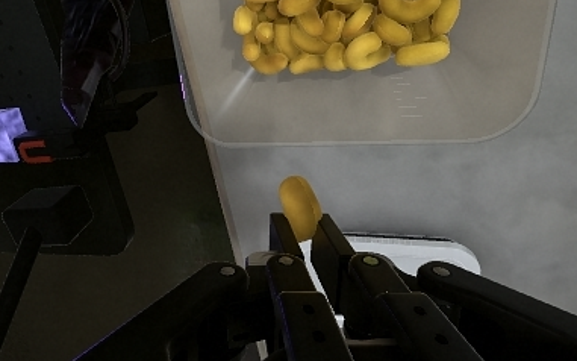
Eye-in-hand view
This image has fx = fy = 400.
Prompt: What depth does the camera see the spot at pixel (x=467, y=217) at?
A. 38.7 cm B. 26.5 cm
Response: A.

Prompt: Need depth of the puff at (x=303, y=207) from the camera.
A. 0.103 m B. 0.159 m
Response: B.

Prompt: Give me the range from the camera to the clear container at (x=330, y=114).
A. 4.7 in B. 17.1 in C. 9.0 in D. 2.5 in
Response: C.

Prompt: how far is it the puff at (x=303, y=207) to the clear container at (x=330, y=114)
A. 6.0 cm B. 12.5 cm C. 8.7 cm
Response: C.

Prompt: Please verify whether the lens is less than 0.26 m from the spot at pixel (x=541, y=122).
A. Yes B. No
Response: B.

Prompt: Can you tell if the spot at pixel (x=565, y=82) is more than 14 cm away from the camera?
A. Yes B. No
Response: A.

